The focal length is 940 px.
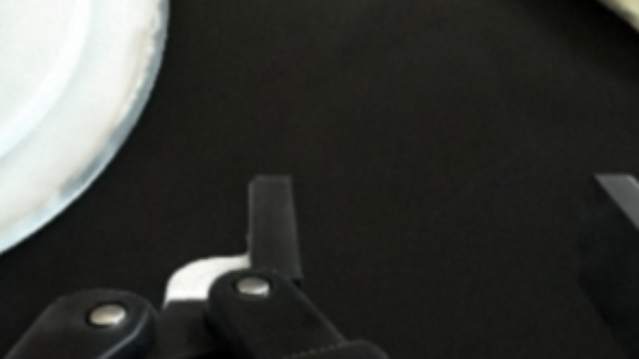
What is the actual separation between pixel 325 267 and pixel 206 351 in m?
0.164

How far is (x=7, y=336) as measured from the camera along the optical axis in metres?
0.269

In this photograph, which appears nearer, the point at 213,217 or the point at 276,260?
the point at 276,260

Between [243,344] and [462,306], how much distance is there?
0.178 metres

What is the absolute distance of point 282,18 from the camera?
0.310 m

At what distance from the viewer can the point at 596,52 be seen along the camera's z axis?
31.3 centimetres

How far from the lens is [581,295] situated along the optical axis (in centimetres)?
28.5

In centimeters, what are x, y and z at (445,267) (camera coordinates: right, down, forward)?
(3.8, 2.6, 28.5)

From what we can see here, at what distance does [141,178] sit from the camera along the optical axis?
0.287 metres

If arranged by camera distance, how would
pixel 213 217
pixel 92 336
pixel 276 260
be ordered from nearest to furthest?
pixel 92 336 → pixel 276 260 → pixel 213 217

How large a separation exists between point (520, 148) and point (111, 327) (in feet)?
0.683

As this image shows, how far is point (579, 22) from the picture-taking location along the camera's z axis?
0.317 m

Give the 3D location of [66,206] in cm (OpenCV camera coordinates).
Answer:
(-7.6, 0.8, 28.0)

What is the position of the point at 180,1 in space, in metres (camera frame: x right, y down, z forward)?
(-0.046, -0.060, 0.309)

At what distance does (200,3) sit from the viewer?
309 millimetres

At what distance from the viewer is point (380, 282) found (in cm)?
28.2

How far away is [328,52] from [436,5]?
0.136ft

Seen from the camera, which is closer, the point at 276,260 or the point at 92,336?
the point at 92,336

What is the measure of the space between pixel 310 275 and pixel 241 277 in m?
0.156

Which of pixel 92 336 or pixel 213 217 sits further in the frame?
pixel 213 217

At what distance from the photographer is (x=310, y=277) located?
281mm

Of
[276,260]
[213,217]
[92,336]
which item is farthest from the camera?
[213,217]
